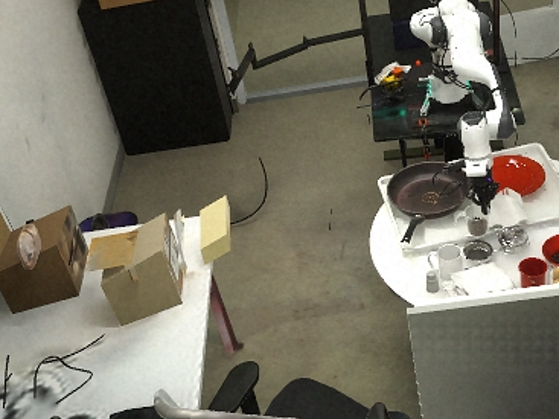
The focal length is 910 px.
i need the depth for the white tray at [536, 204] Roughly 3.22 m.
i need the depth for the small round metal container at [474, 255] Roughly 3.08 m.
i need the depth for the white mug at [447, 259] Roughly 3.04 m.
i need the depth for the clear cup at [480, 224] Roughly 2.97 m.
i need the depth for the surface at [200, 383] Roughly 2.85 m.
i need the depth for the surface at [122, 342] Roughly 3.05 m.
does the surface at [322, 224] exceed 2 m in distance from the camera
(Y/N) Y.
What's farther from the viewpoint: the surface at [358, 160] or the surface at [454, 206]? The surface at [358, 160].
